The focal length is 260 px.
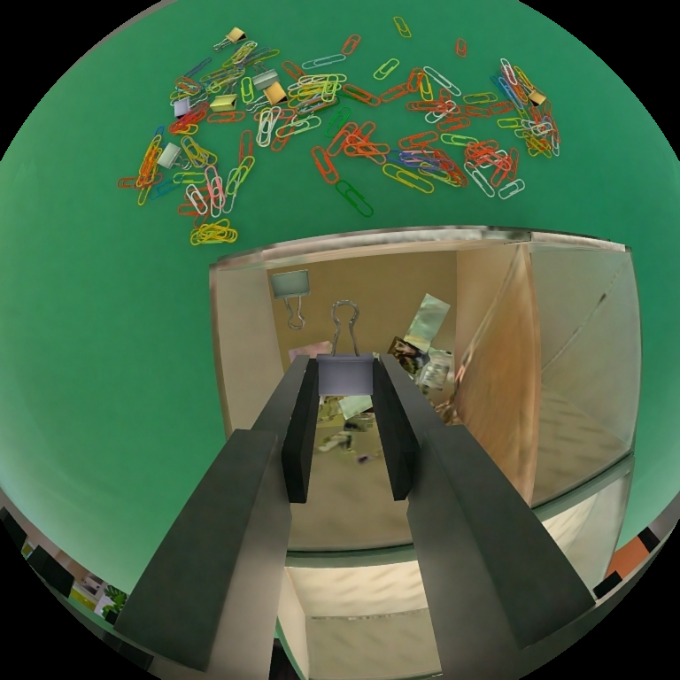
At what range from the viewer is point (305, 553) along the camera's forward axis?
0.221 ft

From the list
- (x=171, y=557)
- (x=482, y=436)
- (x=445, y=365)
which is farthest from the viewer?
(x=445, y=365)

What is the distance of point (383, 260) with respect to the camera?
0.12 metres

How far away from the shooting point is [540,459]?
82 millimetres

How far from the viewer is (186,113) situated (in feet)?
0.37

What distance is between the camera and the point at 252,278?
100 millimetres

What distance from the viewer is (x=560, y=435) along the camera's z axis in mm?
92

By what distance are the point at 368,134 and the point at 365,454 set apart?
0.17 metres

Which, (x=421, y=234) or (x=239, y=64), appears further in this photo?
(x=239, y=64)

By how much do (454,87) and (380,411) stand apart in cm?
21.1

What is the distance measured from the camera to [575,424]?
0.309 feet

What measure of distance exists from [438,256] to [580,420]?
11.8 centimetres

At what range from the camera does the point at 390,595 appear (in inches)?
3.46

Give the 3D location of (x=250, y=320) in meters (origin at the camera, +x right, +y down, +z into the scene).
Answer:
(-0.033, -0.007, 0.094)

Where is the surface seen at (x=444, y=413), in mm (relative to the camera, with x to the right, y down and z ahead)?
(53, 37, 123)

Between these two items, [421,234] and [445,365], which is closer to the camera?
[421,234]
